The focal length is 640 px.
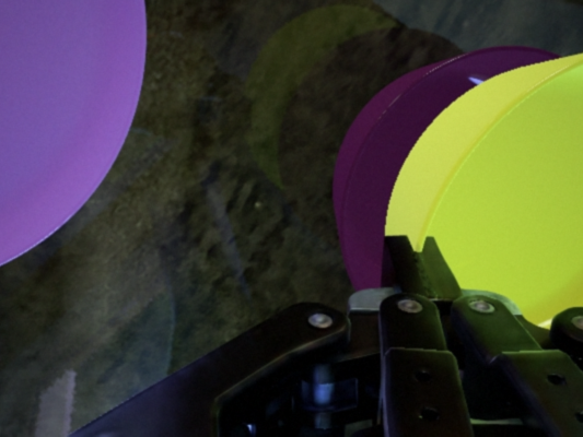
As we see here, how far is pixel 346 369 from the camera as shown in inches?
4.75

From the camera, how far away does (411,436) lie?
85mm

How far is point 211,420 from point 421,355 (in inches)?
1.37

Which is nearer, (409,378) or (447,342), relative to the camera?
(409,378)

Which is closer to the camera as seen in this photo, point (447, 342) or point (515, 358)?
point (515, 358)

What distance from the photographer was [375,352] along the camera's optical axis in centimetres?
12.2

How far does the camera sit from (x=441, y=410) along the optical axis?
9.0cm

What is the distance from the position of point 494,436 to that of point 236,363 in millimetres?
42

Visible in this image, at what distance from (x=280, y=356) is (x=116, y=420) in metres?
0.029

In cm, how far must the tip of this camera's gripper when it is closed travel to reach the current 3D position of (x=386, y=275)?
1.4

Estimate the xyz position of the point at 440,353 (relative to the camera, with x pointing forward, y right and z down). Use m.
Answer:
(0.104, 0.024, 0.022)

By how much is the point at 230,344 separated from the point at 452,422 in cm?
4.2

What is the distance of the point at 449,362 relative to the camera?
0.332ft

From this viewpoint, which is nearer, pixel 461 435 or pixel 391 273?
pixel 461 435

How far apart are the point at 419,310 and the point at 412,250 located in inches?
1.36

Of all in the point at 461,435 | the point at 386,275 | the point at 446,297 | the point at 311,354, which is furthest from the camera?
the point at 386,275

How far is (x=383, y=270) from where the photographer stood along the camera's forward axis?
0.168 meters

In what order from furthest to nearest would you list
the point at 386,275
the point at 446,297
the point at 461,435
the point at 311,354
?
the point at 386,275, the point at 446,297, the point at 311,354, the point at 461,435

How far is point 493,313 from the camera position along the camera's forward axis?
12.4cm

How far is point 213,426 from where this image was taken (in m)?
0.093

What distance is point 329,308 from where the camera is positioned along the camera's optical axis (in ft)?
0.412

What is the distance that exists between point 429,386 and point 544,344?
41 mm

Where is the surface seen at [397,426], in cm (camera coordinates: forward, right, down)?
(8.7, 1.4, 2.8)

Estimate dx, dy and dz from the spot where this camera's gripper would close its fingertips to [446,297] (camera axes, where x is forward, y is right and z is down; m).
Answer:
(-0.037, 0.002, 0.003)

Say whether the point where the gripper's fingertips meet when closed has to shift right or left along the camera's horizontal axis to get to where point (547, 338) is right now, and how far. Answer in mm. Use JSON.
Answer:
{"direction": "right", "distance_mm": 20}

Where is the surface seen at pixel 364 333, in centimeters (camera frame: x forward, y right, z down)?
(12.8, 1.5, 2.3)
